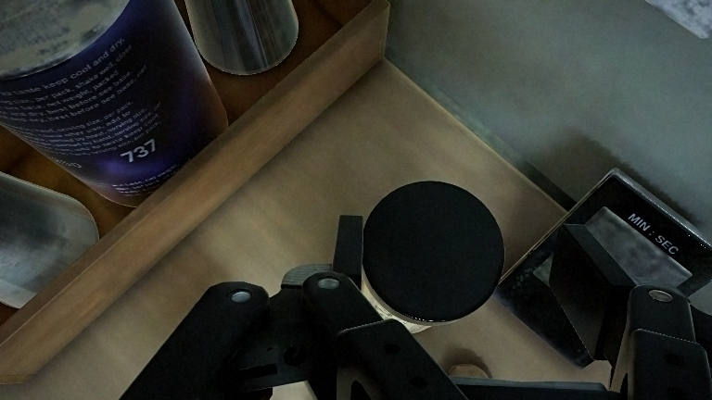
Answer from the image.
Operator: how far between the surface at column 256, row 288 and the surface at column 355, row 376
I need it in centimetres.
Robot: 3 cm
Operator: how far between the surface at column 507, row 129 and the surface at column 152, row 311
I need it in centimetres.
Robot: 22 cm
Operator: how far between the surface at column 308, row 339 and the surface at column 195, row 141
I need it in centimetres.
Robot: 17 cm
